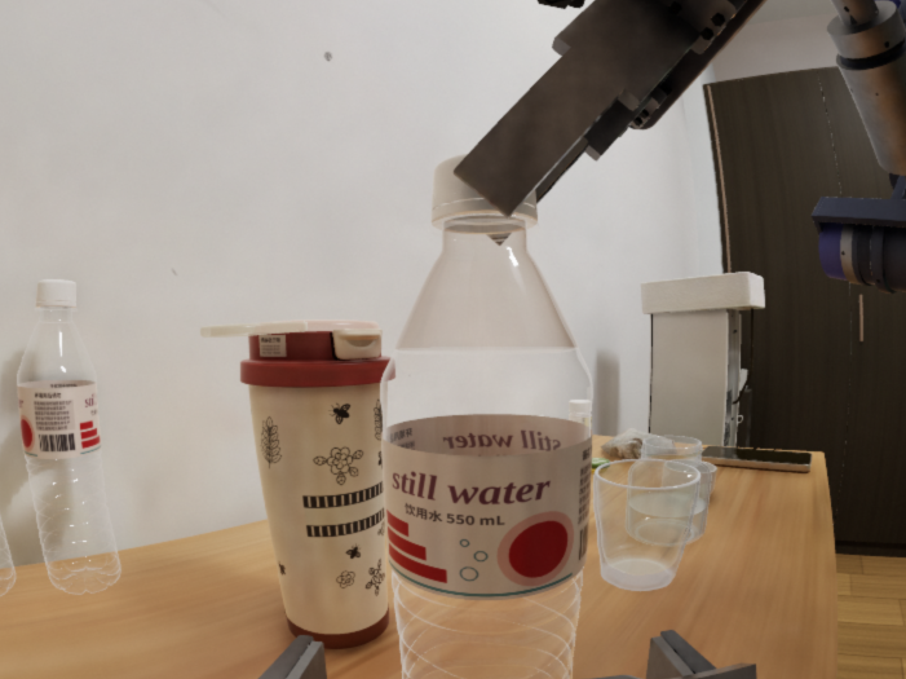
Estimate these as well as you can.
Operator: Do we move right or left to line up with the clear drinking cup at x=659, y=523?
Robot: Right
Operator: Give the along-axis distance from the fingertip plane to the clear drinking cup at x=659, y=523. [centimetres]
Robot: 18.0 cm
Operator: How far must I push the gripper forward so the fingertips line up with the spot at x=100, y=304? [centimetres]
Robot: 18.8 cm
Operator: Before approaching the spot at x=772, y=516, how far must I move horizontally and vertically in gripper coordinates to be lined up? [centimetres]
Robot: Right by 29.4 cm, down by 4.6 cm
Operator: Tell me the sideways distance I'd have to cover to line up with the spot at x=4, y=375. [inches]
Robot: Left by 14.1 in
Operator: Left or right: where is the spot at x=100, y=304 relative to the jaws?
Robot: Left
